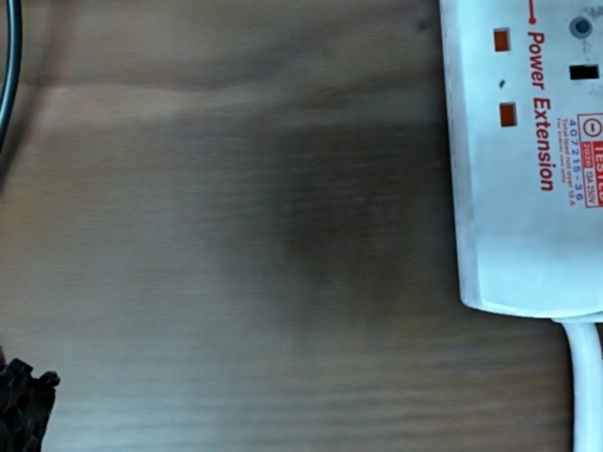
| the black charger cable located at (9, 95) left-right relation to gripper | left |
| point (89, 211) forward separation from the jaw tips along the tool axis | 10.3 centimeters |
| hand move to point (46, 98) | left by 9.1 centimeters, then up by 0.7 centimeters, then forward by 12.7 centimeters |
| forward end effector travel left to the black charger cable located at (9, 95) | 11.1 centimeters |
